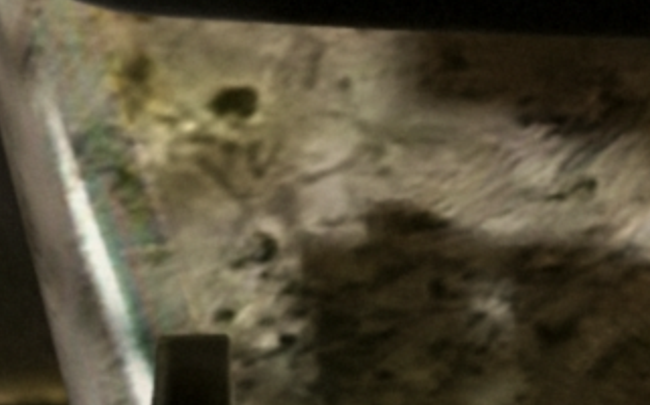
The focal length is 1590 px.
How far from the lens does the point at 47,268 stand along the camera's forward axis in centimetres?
29.2

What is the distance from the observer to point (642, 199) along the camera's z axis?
0.27m

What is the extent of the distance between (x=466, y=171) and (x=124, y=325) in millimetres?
73

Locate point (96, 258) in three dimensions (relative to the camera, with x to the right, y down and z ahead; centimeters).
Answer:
(-4.1, 1.0, 28.3)

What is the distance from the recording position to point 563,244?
28.1cm

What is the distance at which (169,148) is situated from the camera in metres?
0.26

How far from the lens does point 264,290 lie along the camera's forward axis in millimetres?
290

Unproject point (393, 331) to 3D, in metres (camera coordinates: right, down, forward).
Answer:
(0.013, 0.024, 0.298)

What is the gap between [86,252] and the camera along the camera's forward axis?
282mm

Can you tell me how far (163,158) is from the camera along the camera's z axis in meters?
0.27

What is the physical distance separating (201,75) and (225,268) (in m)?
0.05

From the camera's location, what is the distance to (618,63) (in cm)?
25.0

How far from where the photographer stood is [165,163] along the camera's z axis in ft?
0.87

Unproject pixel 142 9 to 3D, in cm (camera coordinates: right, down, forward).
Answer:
(-2.0, -2.1, 16.9)
